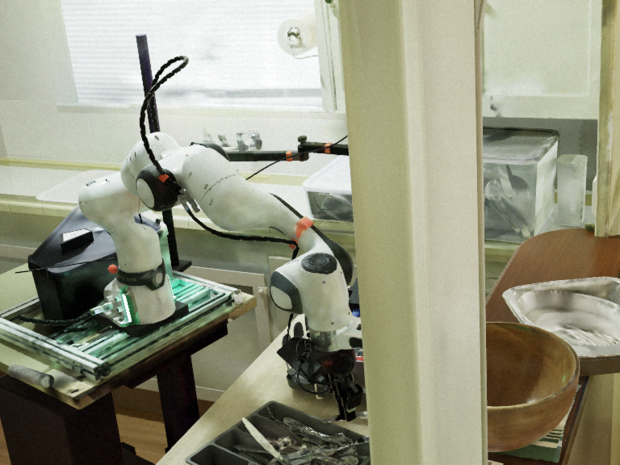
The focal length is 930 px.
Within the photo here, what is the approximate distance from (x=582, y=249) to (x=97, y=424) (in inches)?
56.97

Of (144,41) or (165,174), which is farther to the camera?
(144,41)

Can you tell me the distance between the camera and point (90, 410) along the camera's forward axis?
2.68 m

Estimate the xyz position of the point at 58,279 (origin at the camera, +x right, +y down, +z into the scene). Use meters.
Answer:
(-0.647, 0.122, 2.410)

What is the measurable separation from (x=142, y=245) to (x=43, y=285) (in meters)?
0.35

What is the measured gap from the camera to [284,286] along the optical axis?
70.79 inches

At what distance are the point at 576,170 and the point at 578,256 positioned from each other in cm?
62.0

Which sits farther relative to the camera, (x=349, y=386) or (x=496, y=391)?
(x=349, y=386)

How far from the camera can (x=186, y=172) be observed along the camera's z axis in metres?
1.94

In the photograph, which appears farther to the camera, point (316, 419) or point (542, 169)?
point (542, 169)

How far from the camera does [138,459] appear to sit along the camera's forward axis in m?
3.11

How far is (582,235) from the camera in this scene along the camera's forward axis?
2392 mm

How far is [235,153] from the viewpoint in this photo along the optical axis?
2.68m

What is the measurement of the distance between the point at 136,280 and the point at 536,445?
3.810ft

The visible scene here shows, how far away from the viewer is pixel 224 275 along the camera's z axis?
3285 mm

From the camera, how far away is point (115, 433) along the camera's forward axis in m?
2.77

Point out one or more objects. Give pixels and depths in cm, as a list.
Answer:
- clear plastic box (344, 210): 304.9 cm
- lidded storage box (503, 149): 279.1 cm
- canister (576, 198): 285.7 cm

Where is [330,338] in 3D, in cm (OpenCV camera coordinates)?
(3.9, 20.3, 178.0)
